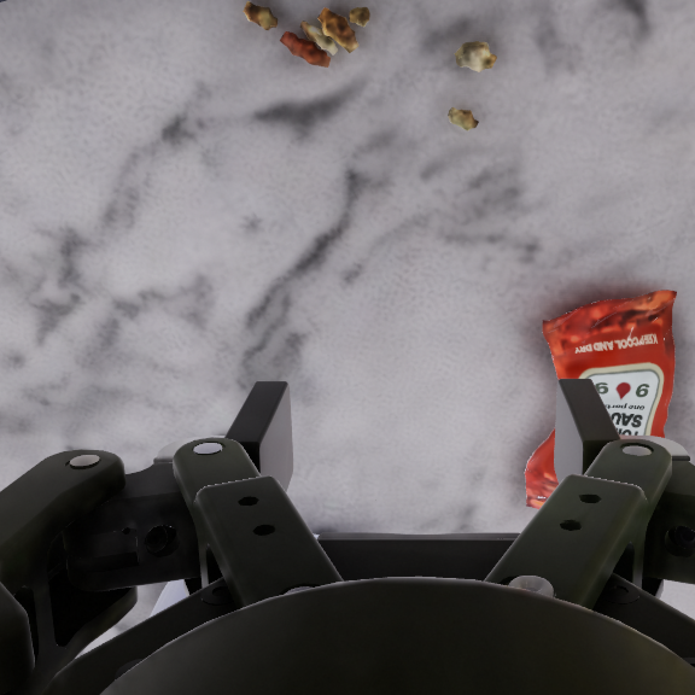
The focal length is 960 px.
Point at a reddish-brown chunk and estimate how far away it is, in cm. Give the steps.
Position in the image: (319, 56)
Opposite edges: (281, 37), (330, 62)
Apparent span = √((330 − 281)² + (62 − 37)²) = 55 px
Actual span ≈ 1.2 cm
Distance from the camera = focal length × actual span / apparent span = 960 × 1.2 / 55 = 20.9 cm
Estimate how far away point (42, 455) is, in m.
0.274
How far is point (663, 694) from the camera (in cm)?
6.9
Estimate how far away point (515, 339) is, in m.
0.257
